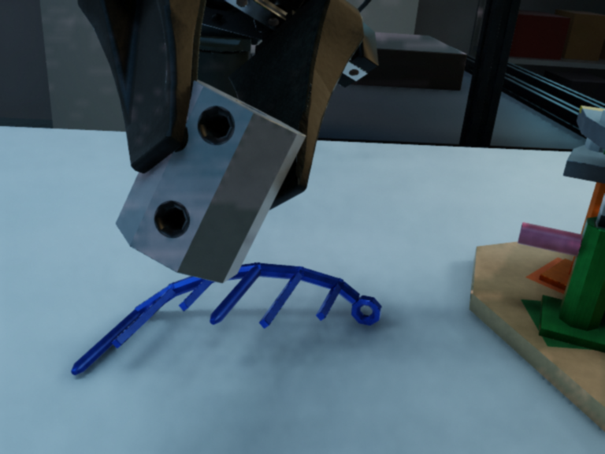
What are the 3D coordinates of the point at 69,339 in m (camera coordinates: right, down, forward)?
(-0.119, 0.057, 0.304)

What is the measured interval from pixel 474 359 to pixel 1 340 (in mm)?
243

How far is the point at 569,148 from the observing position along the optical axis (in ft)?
2.741

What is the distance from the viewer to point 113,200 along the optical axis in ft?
1.531

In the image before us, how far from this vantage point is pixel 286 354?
1.005 ft

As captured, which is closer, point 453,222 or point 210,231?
point 210,231

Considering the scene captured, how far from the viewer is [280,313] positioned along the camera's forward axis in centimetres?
34.0

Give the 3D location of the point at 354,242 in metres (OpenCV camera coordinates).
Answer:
(0.038, 0.011, 0.431)

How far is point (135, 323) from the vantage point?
11.34 inches

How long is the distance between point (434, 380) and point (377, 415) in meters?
0.042

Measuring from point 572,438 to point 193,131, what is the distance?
0.219 metres

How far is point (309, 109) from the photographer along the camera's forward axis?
0.649 ft

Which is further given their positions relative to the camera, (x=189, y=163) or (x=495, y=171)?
(x=495, y=171)

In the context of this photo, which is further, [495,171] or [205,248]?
[495,171]

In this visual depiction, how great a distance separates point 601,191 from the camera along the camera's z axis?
0.344 m

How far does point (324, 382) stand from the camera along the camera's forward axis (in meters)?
0.288

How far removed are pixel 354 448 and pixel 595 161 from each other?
202 mm
